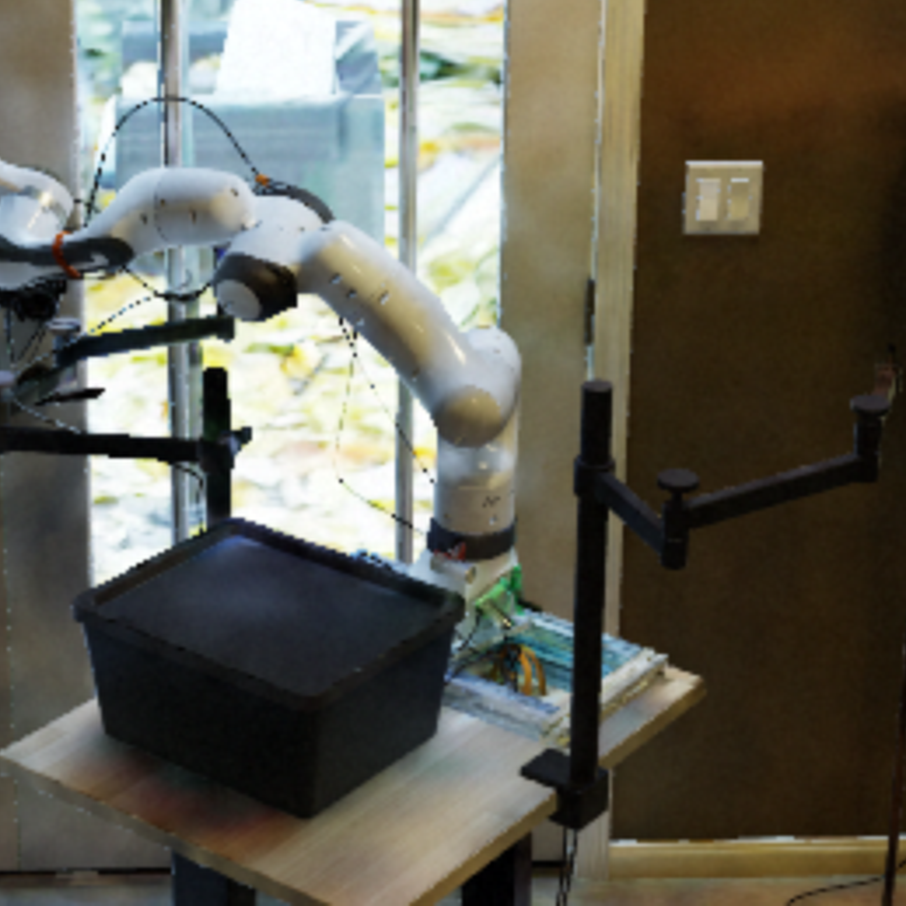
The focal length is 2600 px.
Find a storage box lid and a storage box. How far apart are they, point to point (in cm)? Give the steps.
Storage box lid: pixel (320, 648), depth ≈ 324.2 cm
Storage box: pixel (159, 715), depth ≈ 329.6 cm
Gap across the image ≈ 22.5 cm
Depth gap = 329.6 − 324.2 = 5.4 cm
Distance = √(gap across the image² + depth gap²) = √(22.5² + 5.4²) = 23.1 cm
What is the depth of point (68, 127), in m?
3.89
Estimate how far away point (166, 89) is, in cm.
387.1
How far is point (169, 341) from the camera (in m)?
3.74
